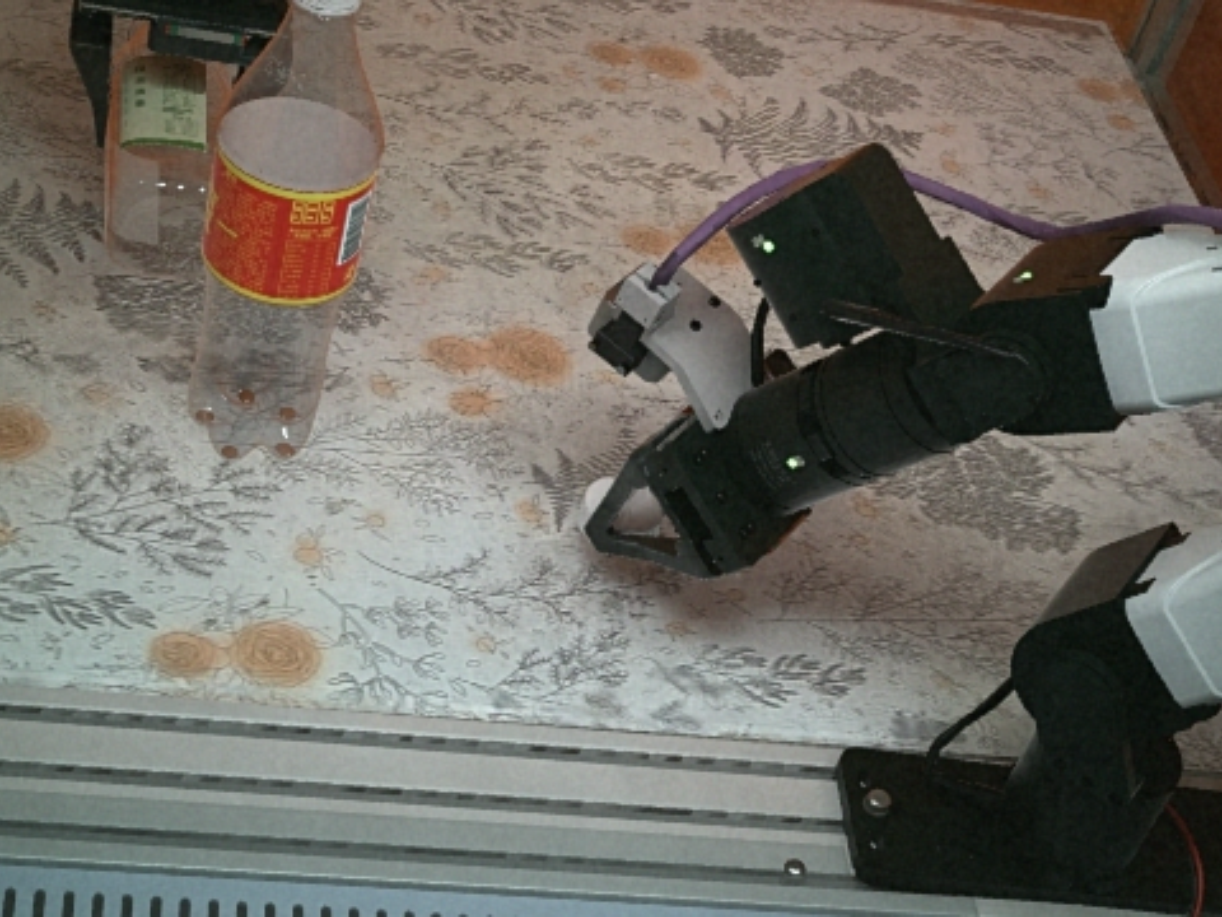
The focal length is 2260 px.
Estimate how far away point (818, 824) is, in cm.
99.0
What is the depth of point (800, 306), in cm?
91.6
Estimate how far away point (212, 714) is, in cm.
95.0
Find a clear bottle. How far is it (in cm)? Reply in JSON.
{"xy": [253, 360], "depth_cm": 102.7}
